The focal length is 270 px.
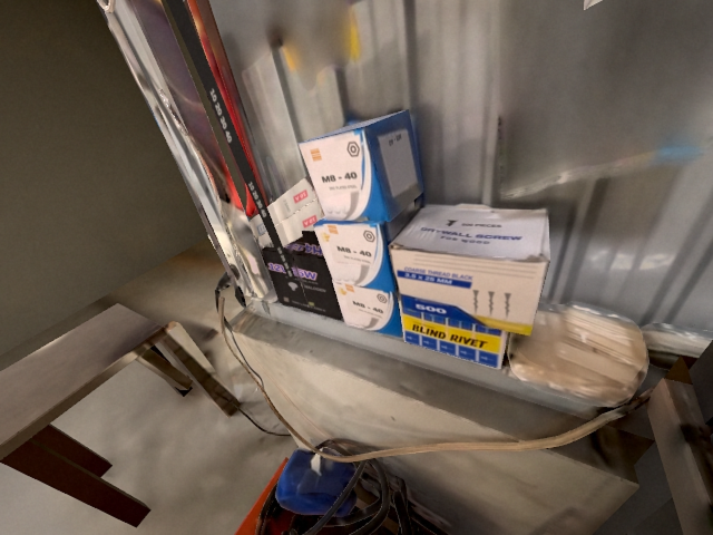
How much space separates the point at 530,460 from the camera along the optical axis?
0.266 metres

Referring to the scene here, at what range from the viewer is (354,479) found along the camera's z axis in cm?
42.6

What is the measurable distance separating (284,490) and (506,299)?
47.4 centimetres

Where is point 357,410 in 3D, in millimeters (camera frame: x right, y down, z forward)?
(1, 218, 404)

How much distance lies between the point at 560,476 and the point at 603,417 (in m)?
0.100

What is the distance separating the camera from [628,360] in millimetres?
223

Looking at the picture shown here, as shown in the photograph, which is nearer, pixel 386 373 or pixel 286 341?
pixel 386 373

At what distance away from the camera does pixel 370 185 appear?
23.7cm

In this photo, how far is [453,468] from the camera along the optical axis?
1.170 ft

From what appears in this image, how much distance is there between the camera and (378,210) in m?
0.247

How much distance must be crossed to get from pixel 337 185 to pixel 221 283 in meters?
0.240

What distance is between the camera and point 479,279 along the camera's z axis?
0.216 meters

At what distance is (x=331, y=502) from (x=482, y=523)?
0.783ft

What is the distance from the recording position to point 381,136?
0.227m

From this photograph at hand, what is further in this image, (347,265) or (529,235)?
(347,265)

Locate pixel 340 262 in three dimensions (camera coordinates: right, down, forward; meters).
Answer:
(-0.019, -0.006, 0.305)

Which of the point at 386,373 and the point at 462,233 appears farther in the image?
the point at 386,373

